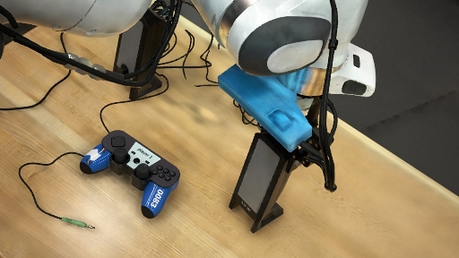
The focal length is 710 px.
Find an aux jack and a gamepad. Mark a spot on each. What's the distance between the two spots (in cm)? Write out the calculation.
Aux jack: at (79, 222), depth ≈ 105.5 cm
Gamepad: at (110, 152), depth ≈ 111.0 cm
Difference across the image ≈ 10.9 cm
Depth difference = 111.0 - 105.5 = 5.5 cm
Total distance = √(difference across the image² + depth difference²) = √(10.9² + 5.5²) = 12.2 cm
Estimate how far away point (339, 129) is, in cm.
127.2
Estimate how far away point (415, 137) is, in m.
2.668
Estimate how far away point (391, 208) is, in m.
1.174
